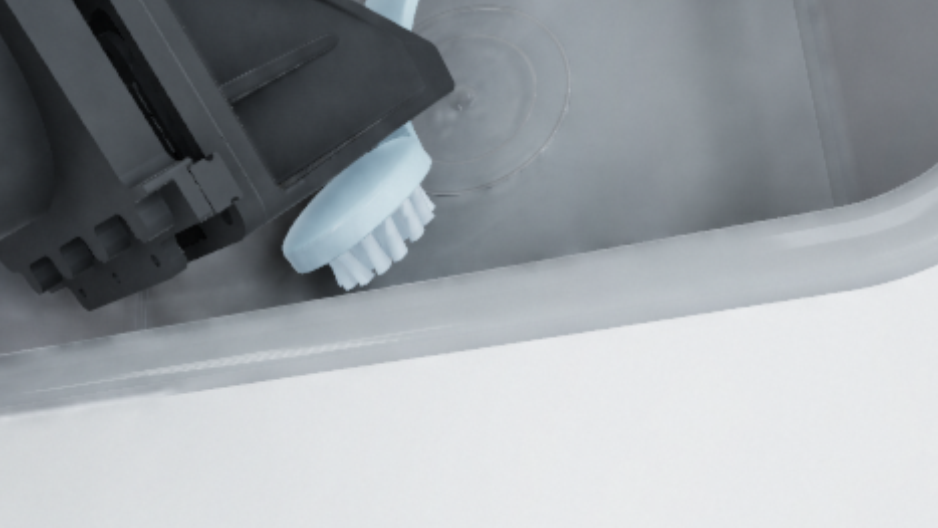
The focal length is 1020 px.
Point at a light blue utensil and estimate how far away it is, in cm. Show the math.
Location: (364, 239)
Edges: (303, 273), (431, 163)
Size in pixels = √((431 - 303)² + (273 - 163)²) = 169 px
True size ≈ 3.8 cm
Depth = focal length × true size / size in pixels = 1020 × 3.8 / 169 = 22.9 cm
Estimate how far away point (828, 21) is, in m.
0.24
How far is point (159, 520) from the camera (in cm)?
18.6
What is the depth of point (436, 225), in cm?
26.0
